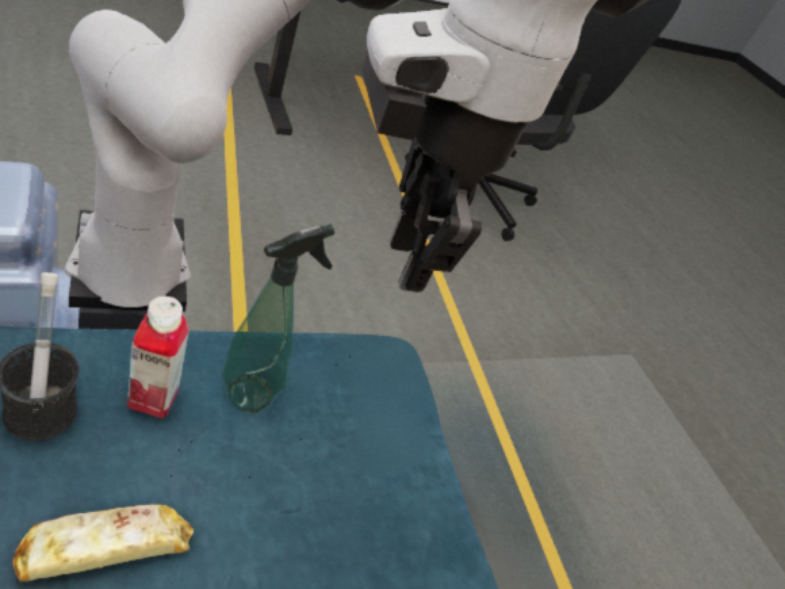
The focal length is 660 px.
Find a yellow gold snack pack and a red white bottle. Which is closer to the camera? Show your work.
Yellow gold snack pack: at (152, 531), depth ≈ 75.0 cm
Red white bottle: at (148, 371), depth ≈ 83.3 cm
Depths: 75.0 < 83.3
Closer to the camera: yellow gold snack pack
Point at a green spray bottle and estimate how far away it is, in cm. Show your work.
Location: (261, 356)
Edges: (232, 339), (292, 353)
Apparent size = √((292 − 232)² + (353 − 339)²) = 62 px
Physical size ≈ 8.1 cm
Depth = focal length × physical size ÷ apparent size = 660 × 8.1 ÷ 62 = 86.2 cm
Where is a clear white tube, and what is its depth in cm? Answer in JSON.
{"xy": [45, 344], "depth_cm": 81.3}
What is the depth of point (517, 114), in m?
0.43
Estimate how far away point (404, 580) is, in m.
0.83
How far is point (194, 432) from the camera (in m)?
0.90
